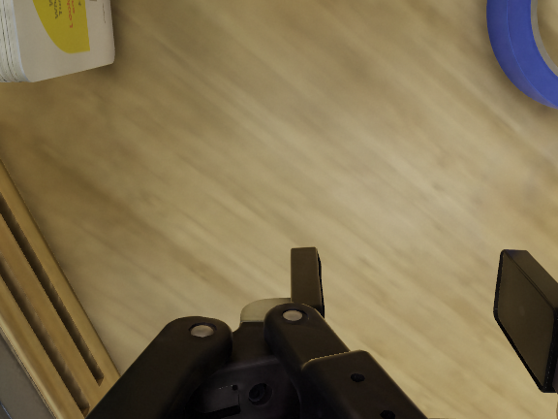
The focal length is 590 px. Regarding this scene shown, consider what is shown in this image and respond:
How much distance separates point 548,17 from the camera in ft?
0.907

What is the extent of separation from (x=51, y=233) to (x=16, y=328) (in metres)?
0.065

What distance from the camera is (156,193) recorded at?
29.8 centimetres

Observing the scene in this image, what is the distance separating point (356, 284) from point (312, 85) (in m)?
0.108

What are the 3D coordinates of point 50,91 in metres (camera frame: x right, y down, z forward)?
(-0.108, -0.056, 0.282)

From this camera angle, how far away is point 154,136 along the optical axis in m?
0.290

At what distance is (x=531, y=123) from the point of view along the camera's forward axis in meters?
0.292

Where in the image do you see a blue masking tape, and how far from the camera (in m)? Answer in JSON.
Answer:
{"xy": [541, 78], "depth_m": 0.260}

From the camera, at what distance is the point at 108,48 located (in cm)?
26.6

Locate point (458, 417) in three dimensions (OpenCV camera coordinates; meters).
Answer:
(0.105, 0.121, 0.343)

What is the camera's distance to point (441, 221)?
1.005 ft

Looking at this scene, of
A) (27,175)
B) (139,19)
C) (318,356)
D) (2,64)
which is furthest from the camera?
(27,175)

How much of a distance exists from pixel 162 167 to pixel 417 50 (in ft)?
0.446

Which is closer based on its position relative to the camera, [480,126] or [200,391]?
[200,391]

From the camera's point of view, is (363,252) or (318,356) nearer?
(318,356)

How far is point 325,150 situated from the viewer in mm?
294

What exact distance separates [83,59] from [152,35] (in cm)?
5.0

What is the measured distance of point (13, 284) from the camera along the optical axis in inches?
10.47
